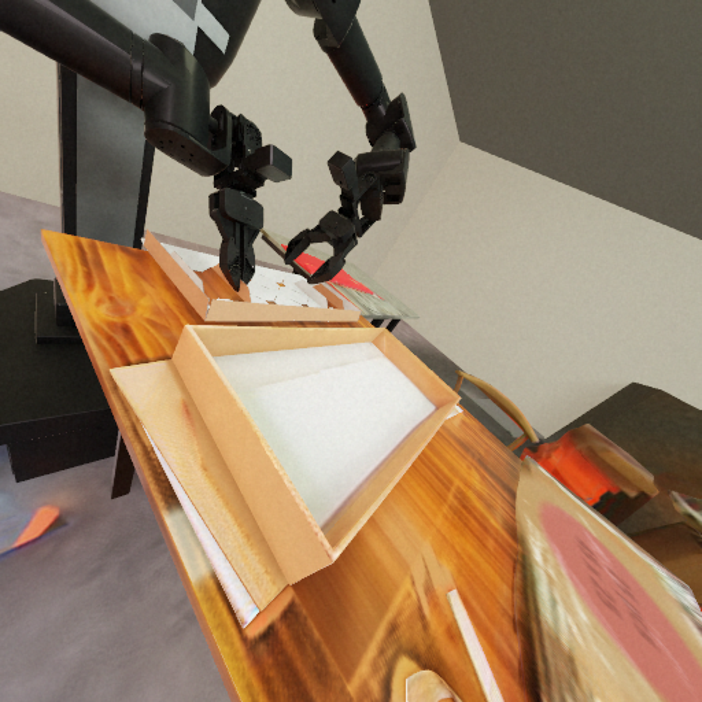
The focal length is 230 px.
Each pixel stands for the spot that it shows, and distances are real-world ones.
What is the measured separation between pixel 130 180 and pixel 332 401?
749mm

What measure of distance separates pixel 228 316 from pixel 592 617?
2.235 ft

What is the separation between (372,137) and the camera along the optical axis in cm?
67.4

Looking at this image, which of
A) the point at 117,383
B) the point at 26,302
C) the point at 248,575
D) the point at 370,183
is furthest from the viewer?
the point at 26,302

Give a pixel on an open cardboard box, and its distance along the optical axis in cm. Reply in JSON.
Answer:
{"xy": [294, 406], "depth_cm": 31.8}

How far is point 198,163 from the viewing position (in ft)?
1.227

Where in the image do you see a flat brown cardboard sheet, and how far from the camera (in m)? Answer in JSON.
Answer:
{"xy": [204, 483], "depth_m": 0.199}

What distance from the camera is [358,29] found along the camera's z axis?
0.500 metres

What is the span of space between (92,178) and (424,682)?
99.7 cm

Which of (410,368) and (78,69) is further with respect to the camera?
(410,368)

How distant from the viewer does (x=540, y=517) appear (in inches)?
17.51

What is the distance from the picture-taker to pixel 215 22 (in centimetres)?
35.9

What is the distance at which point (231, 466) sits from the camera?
21.5 centimetres

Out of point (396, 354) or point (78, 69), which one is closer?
point (78, 69)

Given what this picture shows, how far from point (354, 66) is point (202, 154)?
0.472 metres

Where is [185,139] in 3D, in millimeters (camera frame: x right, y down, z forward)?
(-240, -307, 331)

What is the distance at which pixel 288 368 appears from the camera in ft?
1.232

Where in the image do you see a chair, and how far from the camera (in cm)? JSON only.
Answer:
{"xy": [510, 407], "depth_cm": 114.3}

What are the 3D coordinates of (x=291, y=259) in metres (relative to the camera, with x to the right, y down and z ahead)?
(-0.140, -0.214, 0.536)

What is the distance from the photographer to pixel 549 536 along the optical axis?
41.1 centimetres
